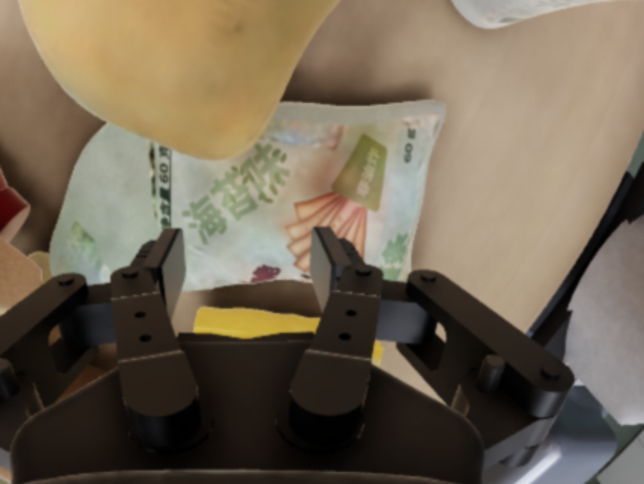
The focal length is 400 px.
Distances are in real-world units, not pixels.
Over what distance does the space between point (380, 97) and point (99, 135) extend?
0.451 ft

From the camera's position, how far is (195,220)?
17.0 centimetres

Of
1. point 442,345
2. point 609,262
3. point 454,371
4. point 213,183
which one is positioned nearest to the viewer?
point 454,371

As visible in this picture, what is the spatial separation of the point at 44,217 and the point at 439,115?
211mm

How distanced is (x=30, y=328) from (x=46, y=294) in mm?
17

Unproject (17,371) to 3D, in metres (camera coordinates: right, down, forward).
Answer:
(-0.066, 0.032, 0.069)

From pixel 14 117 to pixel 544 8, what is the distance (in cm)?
25.6

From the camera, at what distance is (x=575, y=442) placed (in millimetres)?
361

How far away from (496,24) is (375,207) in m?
0.109

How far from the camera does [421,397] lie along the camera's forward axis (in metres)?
0.072

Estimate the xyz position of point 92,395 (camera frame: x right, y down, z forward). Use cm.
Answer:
(-4.1, 3.0, 6.2)

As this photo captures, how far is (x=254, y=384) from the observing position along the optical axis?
0.073 meters

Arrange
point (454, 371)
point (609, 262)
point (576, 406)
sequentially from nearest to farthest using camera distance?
point (454, 371) < point (609, 262) < point (576, 406)

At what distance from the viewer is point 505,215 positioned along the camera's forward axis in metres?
0.228

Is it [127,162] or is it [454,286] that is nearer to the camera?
[454,286]

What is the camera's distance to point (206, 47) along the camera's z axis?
109mm

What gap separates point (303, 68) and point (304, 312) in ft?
0.441

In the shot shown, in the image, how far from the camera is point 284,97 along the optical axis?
178mm

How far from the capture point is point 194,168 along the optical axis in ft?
0.541

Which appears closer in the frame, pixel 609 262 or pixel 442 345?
pixel 442 345

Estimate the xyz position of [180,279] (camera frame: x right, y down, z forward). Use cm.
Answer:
(-5.2, 1.5, 14.3)

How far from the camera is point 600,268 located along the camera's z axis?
241mm
